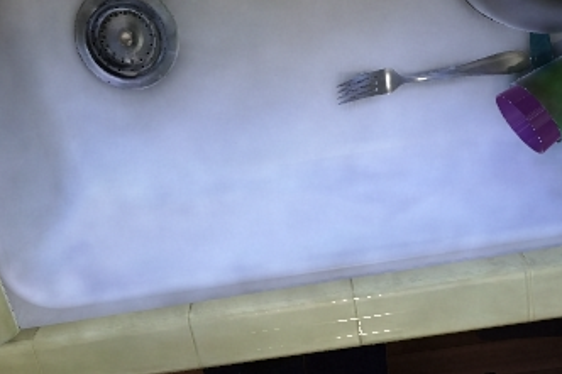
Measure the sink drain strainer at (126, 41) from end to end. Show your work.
Real size ≈ 8.4 cm
Opposite edges: (95, 10), (152, 67)
Size in pixels = √((152 − 95)² + (67 − 10)²) = 81 px
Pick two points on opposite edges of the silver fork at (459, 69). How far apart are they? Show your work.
Real size ≈ 20.4 cm
Opposite edges: (340, 90), (529, 57)
Size in pixels = √((529 − 340)² + (90 − 57)²) = 192 px
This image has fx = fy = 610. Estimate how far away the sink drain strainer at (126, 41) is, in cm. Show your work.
Distance = focal length × real size / size in pixels = 610 × 8.4 / 81 = 63.3 cm
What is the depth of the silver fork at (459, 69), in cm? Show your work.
Distance = focal length × real size / size in pixels = 610 × 20.4 / 192 = 64.8 cm
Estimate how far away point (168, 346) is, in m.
0.586
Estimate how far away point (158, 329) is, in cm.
58.1
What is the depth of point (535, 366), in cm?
171.3
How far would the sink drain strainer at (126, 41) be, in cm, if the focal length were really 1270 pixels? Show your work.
Distance = focal length × real size / size in pixels = 1270 × 8.4 / 81 = 131.7 cm
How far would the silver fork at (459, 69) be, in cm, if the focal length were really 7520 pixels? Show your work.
Distance = focal length × real size / size in pixels = 7520 × 20.4 / 192 = 799.0 cm
